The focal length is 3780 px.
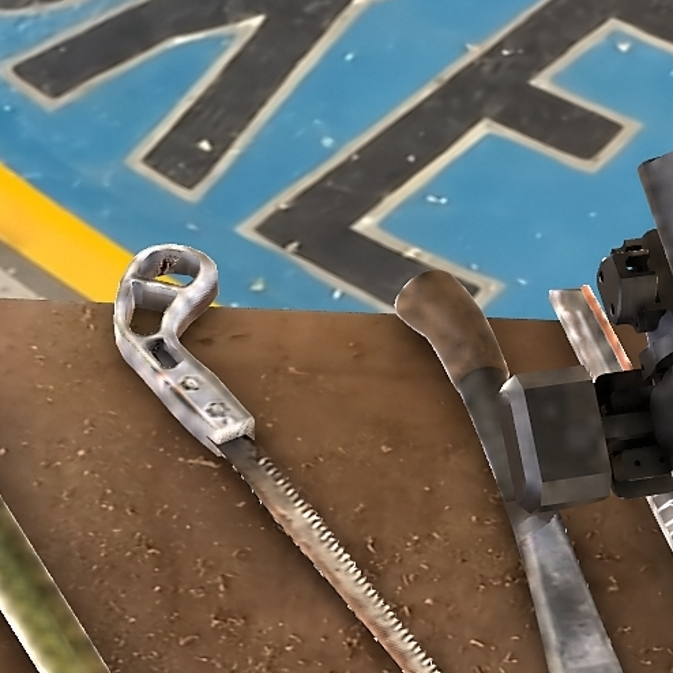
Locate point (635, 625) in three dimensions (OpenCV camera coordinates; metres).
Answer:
(0.140, 0.136, 1.766)

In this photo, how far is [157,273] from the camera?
1.957 meters

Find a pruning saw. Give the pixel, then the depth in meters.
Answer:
(225,416), 1.855 meters

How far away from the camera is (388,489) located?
6.033 feet

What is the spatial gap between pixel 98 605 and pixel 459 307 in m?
0.250

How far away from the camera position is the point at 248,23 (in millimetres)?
3388

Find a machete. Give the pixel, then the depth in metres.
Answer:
(546, 545), 1.794 metres

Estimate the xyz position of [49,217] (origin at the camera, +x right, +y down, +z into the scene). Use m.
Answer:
(-0.242, -0.100, 3.206)

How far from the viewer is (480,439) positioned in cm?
184.9

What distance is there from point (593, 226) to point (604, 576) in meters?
1.393

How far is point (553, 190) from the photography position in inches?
126.05

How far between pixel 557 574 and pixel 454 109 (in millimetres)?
1537

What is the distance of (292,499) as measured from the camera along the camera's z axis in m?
1.823

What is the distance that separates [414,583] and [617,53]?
5.243 feet

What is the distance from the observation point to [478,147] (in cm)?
324.7

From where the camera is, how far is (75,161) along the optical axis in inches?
128.29
